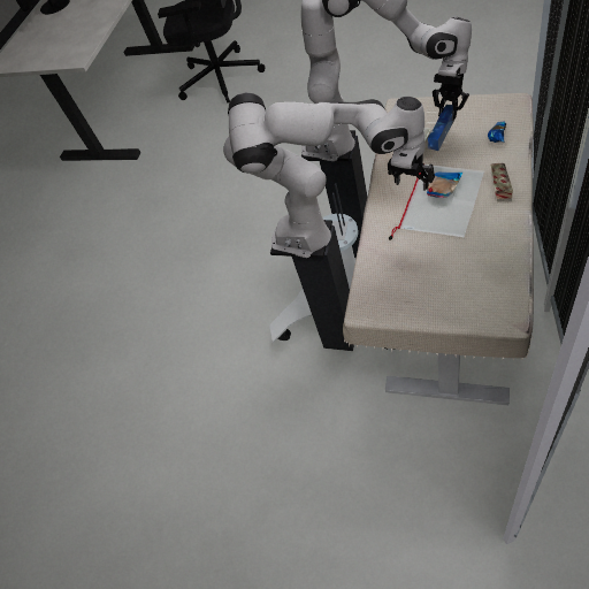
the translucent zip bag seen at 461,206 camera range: 208 centimeters
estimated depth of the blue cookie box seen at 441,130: 212 centimeters
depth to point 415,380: 249 centimeters
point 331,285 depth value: 226 centimeters
